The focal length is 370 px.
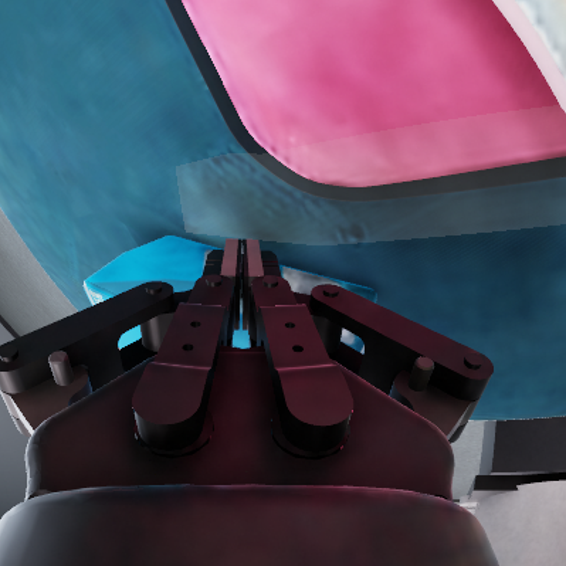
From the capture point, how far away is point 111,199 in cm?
19.4

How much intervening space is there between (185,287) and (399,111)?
121 millimetres

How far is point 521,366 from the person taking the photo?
7.16 inches

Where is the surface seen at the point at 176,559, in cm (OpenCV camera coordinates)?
(-0.7, 2.2, 2.2)

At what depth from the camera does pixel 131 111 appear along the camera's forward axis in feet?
0.47

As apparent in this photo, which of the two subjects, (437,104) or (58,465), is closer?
(58,465)

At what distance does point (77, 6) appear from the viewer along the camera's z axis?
0.357ft

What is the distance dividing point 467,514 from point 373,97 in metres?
0.11

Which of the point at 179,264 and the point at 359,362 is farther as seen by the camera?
the point at 179,264

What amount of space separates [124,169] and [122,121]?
0.098ft

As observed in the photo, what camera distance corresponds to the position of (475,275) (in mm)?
150

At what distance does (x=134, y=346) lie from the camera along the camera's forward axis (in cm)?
11.1

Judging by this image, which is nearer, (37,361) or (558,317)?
(37,361)

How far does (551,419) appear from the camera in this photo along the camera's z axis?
315 millimetres

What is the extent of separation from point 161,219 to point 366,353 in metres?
0.14

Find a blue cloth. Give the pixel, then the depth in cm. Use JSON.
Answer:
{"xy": [260, 199], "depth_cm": 15.6}

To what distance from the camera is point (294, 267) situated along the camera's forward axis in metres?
0.18

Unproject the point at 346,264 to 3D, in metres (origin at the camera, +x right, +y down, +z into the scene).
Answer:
(0.030, -0.008, 0.170)
